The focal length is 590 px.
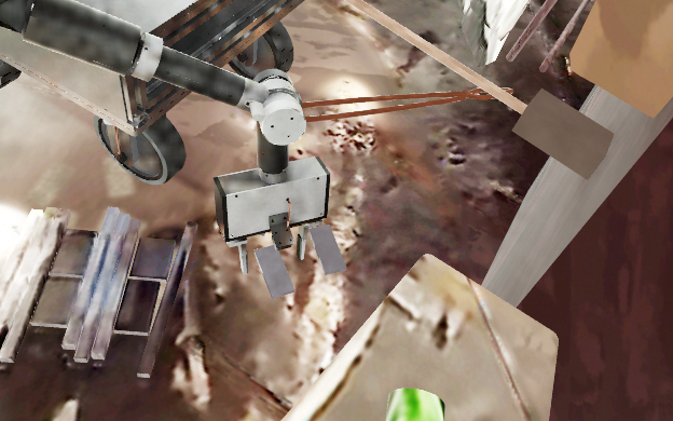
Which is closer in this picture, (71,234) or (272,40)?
(71,234)

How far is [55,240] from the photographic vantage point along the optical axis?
0.926m

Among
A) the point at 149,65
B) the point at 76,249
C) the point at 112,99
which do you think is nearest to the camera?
the point at 149,65

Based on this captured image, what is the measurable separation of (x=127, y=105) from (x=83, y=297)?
0.316m

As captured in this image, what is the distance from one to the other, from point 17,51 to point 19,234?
0.961 ft

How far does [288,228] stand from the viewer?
84.1cm

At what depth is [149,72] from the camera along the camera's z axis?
0.612 metres

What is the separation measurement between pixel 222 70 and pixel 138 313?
1.350 ft

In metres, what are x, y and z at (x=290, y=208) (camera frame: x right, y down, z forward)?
(-0.063, -0.002, 0.819)

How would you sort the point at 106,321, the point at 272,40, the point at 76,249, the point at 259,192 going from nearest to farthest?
the point at 259,192
the point at 106,321
the point at 76,249
the point at 272,40

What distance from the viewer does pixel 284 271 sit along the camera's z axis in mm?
960

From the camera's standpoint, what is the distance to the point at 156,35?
2.301 feet

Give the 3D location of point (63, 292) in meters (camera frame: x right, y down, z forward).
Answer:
(-0.397, 0.118, 0.882)

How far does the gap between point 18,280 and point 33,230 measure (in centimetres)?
8.9

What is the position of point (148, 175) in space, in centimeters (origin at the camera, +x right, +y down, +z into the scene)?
(-30.9, -5.8, 98.8)

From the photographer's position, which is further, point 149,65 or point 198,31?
point 198,31

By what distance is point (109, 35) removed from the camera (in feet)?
1.905

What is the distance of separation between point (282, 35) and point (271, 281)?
1.500 ft

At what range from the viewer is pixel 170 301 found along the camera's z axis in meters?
0.894

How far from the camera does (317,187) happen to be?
83.0 cm

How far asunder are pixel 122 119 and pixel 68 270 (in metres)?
0.286

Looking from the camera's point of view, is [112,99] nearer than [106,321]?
Yes

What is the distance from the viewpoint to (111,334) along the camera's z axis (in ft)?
2.841
